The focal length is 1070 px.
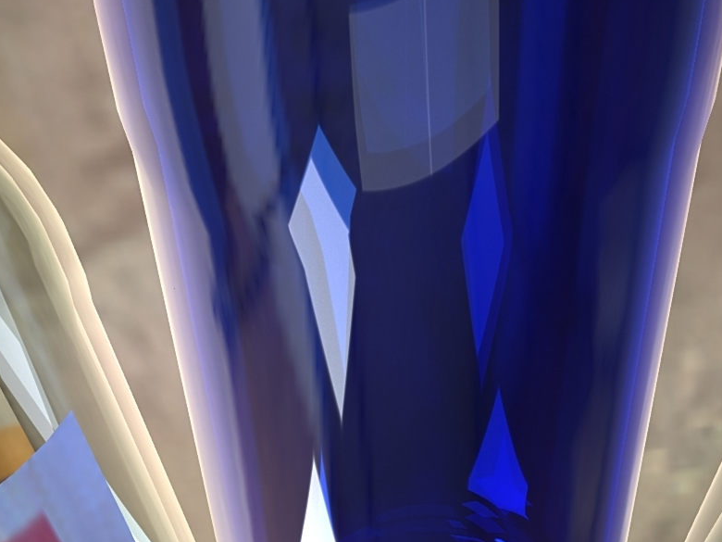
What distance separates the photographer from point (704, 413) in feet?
0.631

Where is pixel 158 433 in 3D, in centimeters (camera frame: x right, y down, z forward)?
(-3.8, 3.1, 20.5)

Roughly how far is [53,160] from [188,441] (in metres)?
0.066

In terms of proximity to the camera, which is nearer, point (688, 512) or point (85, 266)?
point (85, 266)

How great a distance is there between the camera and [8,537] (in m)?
0.138

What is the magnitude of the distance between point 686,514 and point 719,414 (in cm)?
3.0

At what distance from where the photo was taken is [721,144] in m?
0.155

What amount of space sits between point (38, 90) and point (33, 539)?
0.063 m

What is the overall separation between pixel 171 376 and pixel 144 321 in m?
0.014

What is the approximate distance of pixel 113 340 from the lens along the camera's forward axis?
0.622ft

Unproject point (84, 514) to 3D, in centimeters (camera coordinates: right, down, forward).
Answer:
(-3.7, 3.3, 14.7)

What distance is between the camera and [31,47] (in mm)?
152

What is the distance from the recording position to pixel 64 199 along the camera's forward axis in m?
0.170

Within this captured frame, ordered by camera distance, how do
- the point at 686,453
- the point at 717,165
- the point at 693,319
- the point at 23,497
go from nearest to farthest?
the point at 23,497
the point at 717,165
the point at 693,319
the point at 686,453

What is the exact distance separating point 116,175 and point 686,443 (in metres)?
0.113

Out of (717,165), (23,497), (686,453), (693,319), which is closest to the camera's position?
(23,497)

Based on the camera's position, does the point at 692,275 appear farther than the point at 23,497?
Yes

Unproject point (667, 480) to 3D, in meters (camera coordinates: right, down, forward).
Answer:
(0.059, 0.040, 0.205)

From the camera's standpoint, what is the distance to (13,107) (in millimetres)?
159

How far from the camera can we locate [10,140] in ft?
0.535

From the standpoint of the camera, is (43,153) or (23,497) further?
(43,153)

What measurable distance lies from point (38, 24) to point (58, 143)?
0.020m

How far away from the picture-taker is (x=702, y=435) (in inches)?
7.73
